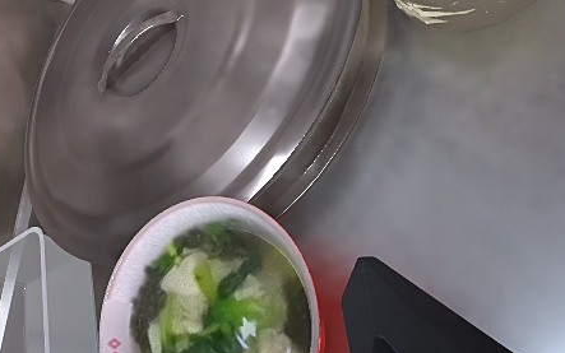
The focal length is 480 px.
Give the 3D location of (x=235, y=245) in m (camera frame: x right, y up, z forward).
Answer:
(-0.037, -0.050, 0.349)

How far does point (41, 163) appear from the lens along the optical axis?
503 millimetres

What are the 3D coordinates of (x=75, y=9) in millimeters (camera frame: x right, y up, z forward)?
(-259, 210, 575)

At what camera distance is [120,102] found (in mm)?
464

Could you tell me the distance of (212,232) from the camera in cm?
36.2

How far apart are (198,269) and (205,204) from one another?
0.051m

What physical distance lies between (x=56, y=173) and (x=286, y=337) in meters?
0.317

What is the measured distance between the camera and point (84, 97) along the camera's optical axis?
0.493 m

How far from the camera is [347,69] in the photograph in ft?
1.362

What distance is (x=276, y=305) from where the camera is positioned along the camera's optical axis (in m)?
0.319

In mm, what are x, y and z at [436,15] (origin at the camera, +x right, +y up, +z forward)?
(93, 104, 373)

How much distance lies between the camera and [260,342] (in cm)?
31.4

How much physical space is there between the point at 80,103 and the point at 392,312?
481mm

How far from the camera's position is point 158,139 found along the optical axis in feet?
1.358

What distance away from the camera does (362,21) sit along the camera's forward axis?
0.431 m
